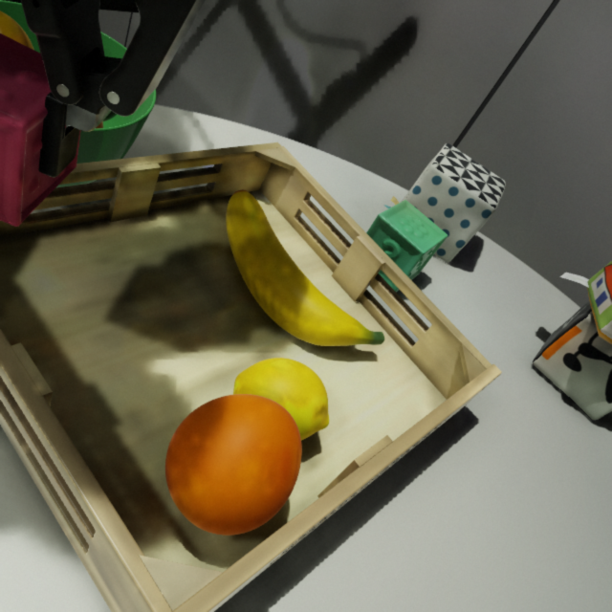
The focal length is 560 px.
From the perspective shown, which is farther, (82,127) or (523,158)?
(523,158)

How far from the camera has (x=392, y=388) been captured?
438 millimetres

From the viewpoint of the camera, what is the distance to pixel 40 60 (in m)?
0.236

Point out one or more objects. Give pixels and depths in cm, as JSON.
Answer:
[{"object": "orange fruit", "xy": [256, 446], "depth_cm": 27.4}, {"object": "yellow banana", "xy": [317, 319], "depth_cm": 41.1}]

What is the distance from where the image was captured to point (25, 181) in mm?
230

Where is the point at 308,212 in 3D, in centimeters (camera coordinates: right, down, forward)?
(0.2, -8.3, 50.2)

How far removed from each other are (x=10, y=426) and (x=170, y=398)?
91 millimetres

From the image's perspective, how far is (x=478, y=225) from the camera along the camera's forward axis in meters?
0.563

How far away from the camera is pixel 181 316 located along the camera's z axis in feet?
1.301

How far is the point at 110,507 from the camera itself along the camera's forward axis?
0.248 metres

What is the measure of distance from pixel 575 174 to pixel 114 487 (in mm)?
1080

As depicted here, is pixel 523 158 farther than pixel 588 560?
Yes

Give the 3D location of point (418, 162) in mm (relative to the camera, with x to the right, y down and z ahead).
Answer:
(264, -338, 1324)

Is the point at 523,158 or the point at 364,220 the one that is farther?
the point at 523,158

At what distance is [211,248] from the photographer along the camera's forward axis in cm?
45.6

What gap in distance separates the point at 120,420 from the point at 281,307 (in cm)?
14.1

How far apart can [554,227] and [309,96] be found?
0.709 metres

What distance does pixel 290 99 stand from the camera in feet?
5.003
